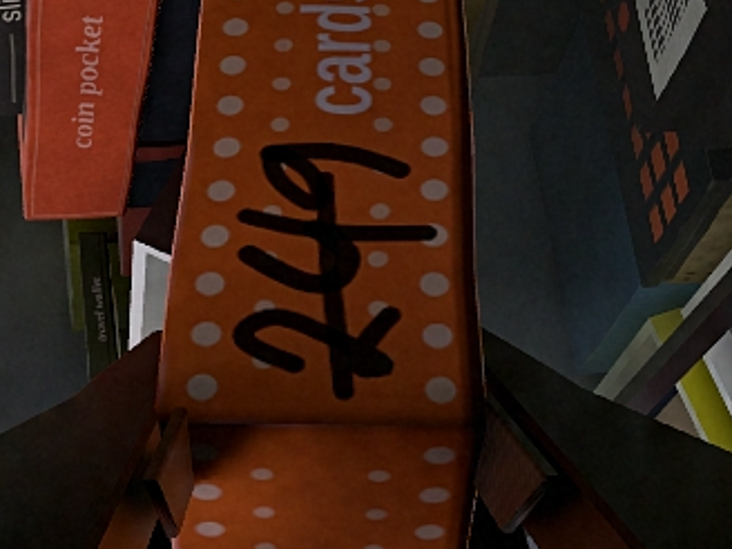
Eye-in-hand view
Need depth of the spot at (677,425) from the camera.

It's roughly 671 millimetres from the lens.

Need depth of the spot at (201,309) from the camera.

It's roughly 134 millimetres from the lens.

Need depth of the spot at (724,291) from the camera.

It's roughly 307 millimetres from the lens.

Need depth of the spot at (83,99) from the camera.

It's roughly 460 millimetres from the lens.

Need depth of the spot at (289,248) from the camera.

It's roughly 139 millimetres from the lens.

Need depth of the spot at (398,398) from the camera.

It's roughly 129 millimetres from the lens.

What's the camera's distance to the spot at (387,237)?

I'd say 140 millimetres.

